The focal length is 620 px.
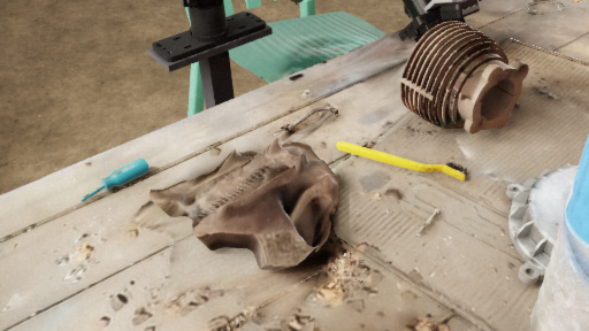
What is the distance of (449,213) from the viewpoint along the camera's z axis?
73.1cm

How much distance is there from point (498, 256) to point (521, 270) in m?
0.039

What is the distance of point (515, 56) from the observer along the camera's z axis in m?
1.004

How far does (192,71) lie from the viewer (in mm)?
1649

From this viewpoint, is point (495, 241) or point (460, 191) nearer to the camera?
point (495, 241)

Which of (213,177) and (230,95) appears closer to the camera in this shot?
(213,177)

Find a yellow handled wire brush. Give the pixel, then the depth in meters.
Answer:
[460, 175], 0.769 meters

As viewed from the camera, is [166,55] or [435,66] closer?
[435,66]

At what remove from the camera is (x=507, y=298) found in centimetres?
63.2

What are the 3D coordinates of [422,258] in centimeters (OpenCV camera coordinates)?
(14.0, 10.1, 67.9)

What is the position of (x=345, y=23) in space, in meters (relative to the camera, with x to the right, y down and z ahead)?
(0.126, -0.350, 1.531)

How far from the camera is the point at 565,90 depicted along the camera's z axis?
92.2cm

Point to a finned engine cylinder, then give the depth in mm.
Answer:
(445,72), 799 mm

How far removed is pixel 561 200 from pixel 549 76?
0.345 metres

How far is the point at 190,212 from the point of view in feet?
2.378

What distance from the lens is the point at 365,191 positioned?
768mm

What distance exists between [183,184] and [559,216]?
0.440m

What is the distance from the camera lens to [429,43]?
820 mm

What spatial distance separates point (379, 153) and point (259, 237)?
0.713ft

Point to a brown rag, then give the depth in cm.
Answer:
(236, 206), 71.5 cm
